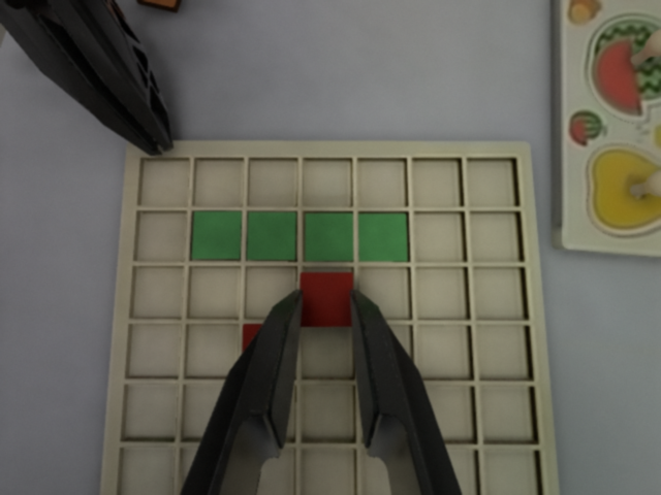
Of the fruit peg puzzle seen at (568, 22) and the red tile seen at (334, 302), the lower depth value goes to the red tile.
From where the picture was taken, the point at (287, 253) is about 10.8 cm away.
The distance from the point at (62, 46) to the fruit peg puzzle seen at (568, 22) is 24.3 cm.
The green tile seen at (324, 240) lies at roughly 10.8 cm from the camera.
